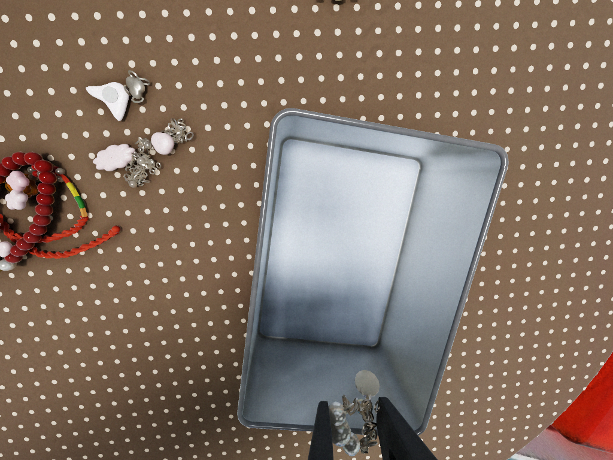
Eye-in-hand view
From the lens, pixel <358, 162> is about 167 millimeters away.
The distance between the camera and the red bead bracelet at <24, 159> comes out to 144 millimeters.
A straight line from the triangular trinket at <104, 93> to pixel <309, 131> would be 120 millimeters long.
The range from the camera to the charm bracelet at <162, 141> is 149 millimeters.
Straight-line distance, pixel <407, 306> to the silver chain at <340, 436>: 93 millimeters.
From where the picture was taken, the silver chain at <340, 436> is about 94 millimeters away.
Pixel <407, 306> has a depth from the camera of 165 millimeters.
